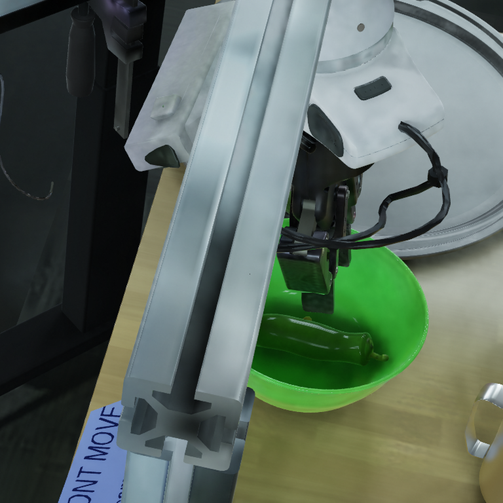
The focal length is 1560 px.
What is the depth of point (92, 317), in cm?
197.2
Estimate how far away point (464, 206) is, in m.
1.25
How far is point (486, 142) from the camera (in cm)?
130.3
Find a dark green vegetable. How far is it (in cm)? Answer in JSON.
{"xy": [319, 336], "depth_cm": 109.3}
